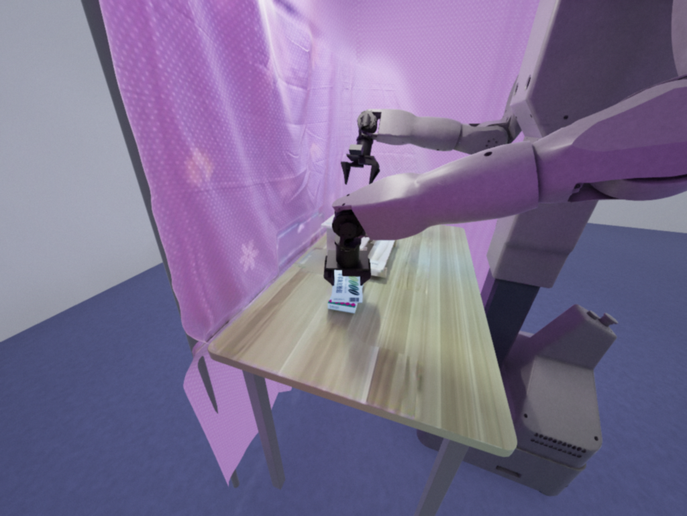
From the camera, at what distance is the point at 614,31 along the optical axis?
1.536 ft

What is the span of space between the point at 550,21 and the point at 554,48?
4.8cm

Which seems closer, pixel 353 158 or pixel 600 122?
pixel 600 122

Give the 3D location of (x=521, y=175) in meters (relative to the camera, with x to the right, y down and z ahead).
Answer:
(0.232, -0.108, 0.323)

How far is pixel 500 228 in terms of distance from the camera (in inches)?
30.79

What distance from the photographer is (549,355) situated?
0.848 meters

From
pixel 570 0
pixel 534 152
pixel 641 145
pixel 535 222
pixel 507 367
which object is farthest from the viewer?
pixel 507 367

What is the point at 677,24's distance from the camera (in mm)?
308

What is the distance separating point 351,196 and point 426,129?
54.8 centimetres

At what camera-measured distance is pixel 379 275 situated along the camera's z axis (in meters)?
0.800

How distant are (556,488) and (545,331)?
51.3 centimetres

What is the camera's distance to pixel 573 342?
800mm

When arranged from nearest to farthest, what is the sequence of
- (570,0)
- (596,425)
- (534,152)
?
(534,152) → (570,0) → (596,425)

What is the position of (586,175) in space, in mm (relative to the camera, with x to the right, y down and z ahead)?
(285, -97, 291)

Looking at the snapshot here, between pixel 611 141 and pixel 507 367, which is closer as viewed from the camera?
pixel 611 141

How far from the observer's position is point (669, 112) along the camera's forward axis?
0.814ft

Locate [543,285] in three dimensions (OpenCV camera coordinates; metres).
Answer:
(0.582, 0.079, 0.720)

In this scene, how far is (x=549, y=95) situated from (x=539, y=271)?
1.451ft

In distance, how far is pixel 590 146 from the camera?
0.914ft

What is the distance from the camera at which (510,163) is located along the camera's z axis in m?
0.328

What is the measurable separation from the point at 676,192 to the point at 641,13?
1.419 ft

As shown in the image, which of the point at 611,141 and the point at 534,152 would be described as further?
the point at 534,152

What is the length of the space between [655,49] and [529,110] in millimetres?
194
